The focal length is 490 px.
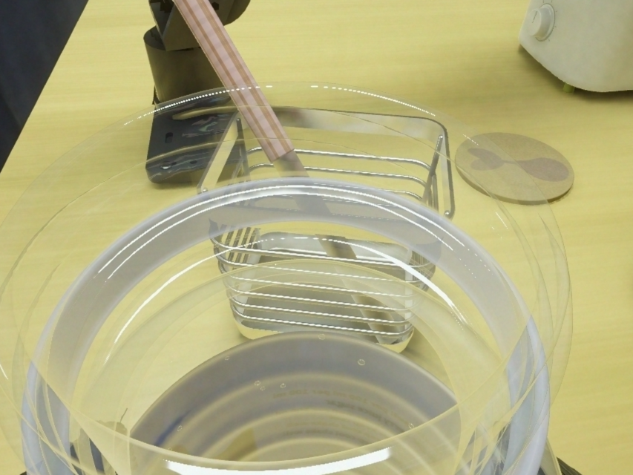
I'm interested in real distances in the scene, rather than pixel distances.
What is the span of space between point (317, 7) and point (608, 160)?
40.7 centimetres

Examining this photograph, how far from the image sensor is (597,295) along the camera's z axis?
29.4 cm

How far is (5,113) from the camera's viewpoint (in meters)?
1.19

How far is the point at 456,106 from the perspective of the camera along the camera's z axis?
454 millimetres

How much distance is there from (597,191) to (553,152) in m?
0.05

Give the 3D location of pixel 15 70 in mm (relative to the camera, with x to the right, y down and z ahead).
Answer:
(-635, -353, 1039)

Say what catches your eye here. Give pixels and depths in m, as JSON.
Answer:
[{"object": "pink striped utensil", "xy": [202, 18], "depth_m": 0.227}]

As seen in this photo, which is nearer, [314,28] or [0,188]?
[0,188]

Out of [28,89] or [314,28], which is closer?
[314,28]

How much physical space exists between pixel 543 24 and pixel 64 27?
938 mm

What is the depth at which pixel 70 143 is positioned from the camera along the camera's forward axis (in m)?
0.41

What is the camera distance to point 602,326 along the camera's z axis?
27.7cm

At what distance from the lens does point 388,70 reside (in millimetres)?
504

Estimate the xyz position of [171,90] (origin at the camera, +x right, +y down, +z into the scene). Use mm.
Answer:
(-115, -117, 388)

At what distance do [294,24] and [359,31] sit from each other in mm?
80

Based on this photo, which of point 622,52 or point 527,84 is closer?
point 622,52

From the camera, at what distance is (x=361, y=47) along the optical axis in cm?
54.4

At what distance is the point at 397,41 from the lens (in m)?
0.56
